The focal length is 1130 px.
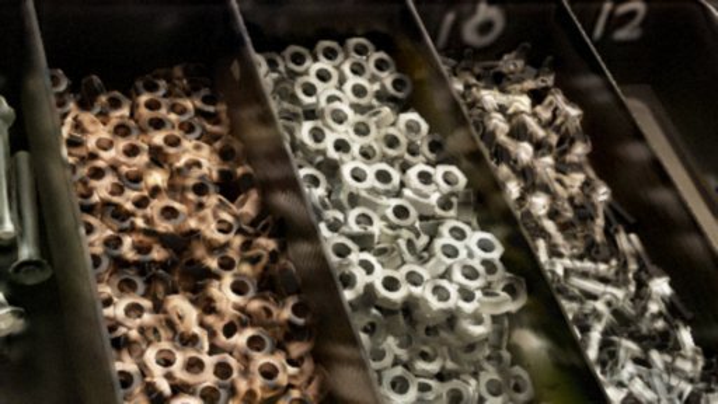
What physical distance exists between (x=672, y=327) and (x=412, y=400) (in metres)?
0.066

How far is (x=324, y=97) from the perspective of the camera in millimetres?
255

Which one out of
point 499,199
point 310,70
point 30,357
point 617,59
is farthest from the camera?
point 617,59

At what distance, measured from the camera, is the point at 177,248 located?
0.223 m

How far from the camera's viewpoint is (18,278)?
0.693 feet

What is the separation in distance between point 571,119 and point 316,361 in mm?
96

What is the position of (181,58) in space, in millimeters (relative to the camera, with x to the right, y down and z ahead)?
(-40, -32, 255)

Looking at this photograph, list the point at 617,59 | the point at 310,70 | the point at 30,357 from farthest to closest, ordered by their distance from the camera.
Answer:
1. the point at 617,59
2. the point at 310,70
3. the point at 30,357

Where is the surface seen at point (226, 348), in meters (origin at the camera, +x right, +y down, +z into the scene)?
(-0.025, 0.027, 0.212)

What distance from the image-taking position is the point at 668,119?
0.309 metres

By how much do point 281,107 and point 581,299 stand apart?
0.078m

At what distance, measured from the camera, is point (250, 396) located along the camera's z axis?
20.6 cm

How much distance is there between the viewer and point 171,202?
0.228m

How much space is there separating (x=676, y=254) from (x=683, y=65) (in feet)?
0.252

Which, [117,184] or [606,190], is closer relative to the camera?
[117,184]

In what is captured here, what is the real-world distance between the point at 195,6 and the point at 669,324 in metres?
0.124

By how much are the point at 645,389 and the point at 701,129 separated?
0.343 ft

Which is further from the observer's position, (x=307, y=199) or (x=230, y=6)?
(x=230, y=6)

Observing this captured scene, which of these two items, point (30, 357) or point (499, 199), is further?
point (499, 199)

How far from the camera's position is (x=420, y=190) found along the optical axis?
0.240 m

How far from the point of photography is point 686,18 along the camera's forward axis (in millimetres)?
305

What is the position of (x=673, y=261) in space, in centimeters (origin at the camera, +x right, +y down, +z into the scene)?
(7.0, 1.3, 25.3)

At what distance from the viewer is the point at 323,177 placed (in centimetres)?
23.2
